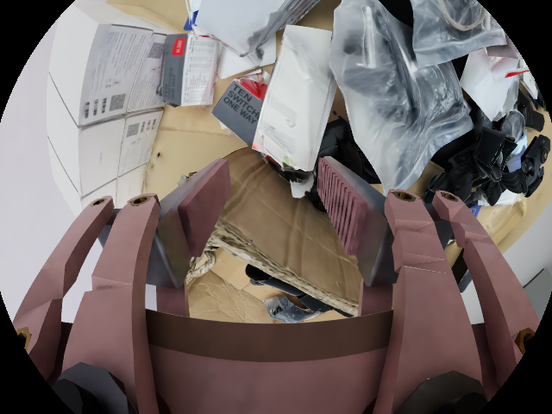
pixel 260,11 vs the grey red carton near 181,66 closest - Pixel 260,11.
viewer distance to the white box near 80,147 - 16 centimetres.
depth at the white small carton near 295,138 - 12 centimetres.
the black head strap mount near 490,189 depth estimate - 15 centimetres.
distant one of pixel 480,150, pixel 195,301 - Pixel 195,301.
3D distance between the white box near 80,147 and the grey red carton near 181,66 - 17 centimetres.
